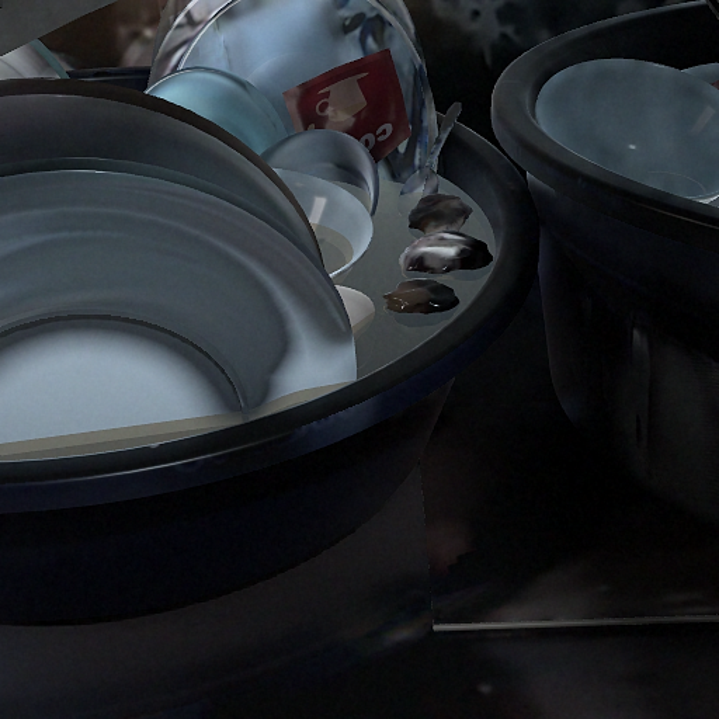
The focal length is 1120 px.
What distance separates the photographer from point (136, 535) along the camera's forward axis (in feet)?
1.662

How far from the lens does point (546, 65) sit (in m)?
0.747

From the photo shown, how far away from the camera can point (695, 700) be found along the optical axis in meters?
0.501

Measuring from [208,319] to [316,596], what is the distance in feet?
0.601

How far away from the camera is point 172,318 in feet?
1.493

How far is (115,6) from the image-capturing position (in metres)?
0.888

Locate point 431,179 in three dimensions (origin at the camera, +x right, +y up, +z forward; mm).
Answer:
(47, 118, 731)

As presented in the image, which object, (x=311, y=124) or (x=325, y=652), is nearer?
(x=325, y=652)

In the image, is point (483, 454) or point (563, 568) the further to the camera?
point (483, 454)

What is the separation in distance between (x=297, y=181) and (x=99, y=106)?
27.1cm

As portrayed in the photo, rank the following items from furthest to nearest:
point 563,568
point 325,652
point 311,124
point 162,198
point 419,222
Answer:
point 311,124
point 419,222
point 563,568
point 325,652
point 162,198

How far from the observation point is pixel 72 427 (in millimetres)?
483

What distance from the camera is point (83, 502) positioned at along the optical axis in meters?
0.449

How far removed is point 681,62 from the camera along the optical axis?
872mm

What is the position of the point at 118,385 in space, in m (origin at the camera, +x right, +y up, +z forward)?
(-0.102, -0.011, 0.473)

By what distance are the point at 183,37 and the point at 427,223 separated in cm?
28.3

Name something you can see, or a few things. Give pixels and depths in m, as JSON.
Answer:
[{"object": "white bowl", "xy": [323, 202], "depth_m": 0.688}]
